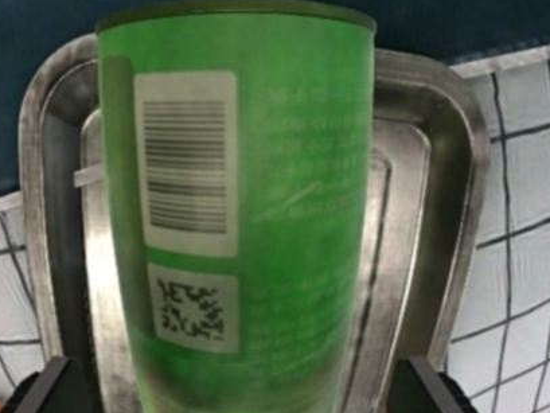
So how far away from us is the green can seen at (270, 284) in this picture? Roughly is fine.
3 in.
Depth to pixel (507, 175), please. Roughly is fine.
6 in.
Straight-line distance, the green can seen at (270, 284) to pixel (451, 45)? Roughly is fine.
5 in.
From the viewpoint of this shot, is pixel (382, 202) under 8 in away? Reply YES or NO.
YES.
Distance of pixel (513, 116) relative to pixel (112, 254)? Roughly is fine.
7 in.
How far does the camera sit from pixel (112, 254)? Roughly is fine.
6 in.
